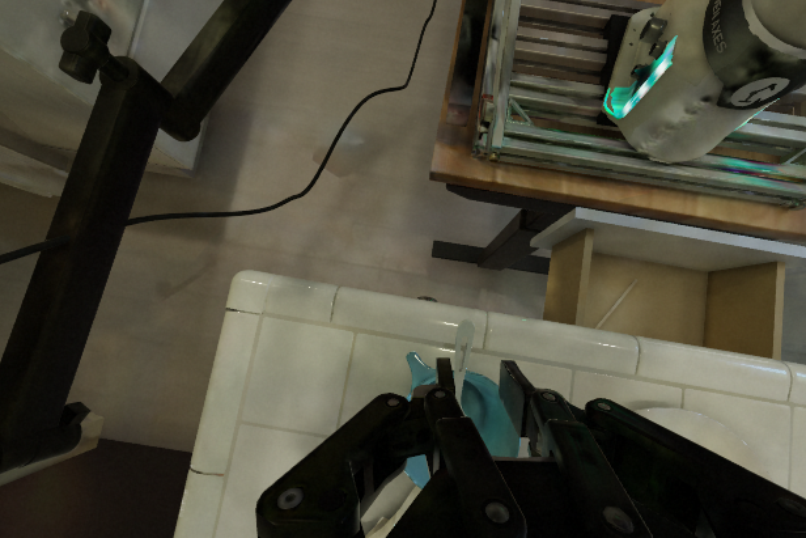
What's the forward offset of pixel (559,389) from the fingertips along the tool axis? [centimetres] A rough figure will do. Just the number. 12
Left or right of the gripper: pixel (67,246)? left
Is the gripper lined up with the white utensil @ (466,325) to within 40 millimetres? Yes.
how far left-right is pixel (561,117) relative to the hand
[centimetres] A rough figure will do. right by 18
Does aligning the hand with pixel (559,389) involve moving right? Yes.
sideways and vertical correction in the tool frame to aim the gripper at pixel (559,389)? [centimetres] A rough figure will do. right by 11, then down by 7
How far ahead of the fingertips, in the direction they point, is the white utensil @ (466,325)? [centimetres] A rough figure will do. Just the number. 4
